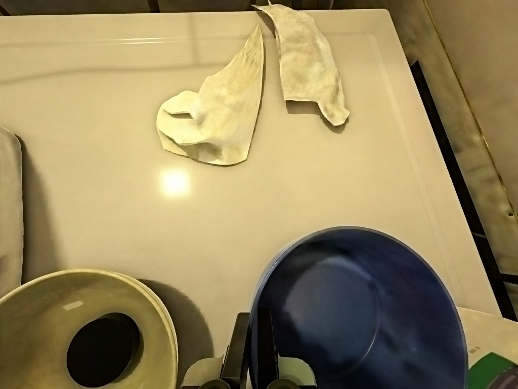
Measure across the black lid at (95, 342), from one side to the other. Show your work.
Real span ≈ 4.9 cm
Opposite edges: (81, 328), (123, 370)
Apparent span = √((123 − 81)² + (370 − 328)²) = 59 px
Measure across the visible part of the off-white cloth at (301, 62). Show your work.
Real span ≈ 6.6 cm
Opposite edges: (279, 70), (331, 52)
Apparent span = √((331 − 279)² + (70 − 52)²) = 55 px
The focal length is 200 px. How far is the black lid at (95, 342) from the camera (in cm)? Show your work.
Distance from the camera = focal length × real span / apparent span = 200 × 4.9 / 59 = 16.6 cm
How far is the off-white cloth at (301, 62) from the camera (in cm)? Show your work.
Distance from the camera = focal length × real span / apparent span = 200 × 6.6 / 55 = 24.0 cm
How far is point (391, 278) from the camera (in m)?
0.131
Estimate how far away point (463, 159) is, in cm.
31.9
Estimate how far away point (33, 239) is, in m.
0.188
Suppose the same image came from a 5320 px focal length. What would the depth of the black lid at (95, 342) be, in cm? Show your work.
Distance from the camera = focal length × real span / apparent span = 5320 × 4.9 / 59 = 441.8 cm
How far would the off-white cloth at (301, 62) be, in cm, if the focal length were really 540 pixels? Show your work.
Distance from the camera = focal length × real span / apparent span = 540 × 6.6 / 55 = 64.8 cm
